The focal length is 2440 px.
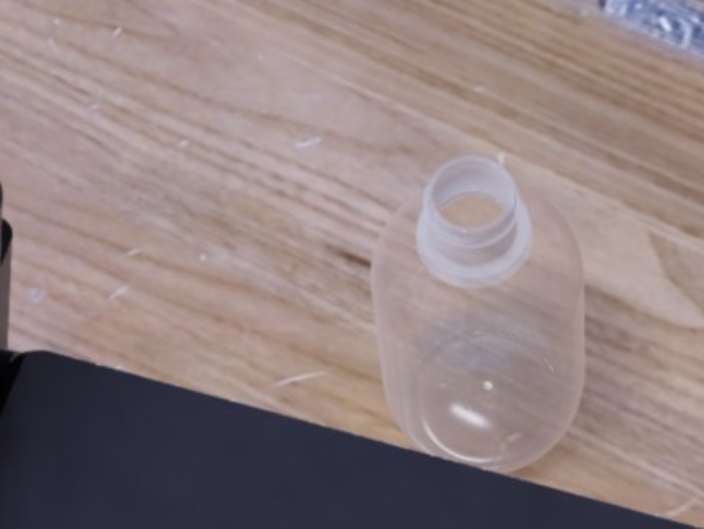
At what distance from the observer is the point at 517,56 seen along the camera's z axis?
85.2cm

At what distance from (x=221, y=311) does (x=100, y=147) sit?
0.255 feet

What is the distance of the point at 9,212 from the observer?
0.839m

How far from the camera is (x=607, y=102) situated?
0.841 m

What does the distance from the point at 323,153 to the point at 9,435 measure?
1.662ft

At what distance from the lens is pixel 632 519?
349 millimetres

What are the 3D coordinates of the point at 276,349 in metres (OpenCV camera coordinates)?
(-0.025, 0.028, 0.808)

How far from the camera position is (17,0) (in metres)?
0.879

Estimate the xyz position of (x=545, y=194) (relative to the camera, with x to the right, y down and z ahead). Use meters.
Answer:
(0.066, -0.024, 0.826)

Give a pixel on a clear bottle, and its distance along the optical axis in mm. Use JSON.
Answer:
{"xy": [444, 358], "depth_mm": 698}

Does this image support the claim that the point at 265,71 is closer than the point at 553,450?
No

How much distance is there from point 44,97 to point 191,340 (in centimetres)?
11.0

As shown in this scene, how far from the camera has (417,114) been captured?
84.5 cm

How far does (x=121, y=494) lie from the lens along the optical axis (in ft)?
1.100

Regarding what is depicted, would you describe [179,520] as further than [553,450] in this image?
No

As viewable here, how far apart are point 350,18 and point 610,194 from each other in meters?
0.116

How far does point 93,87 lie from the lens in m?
0.860
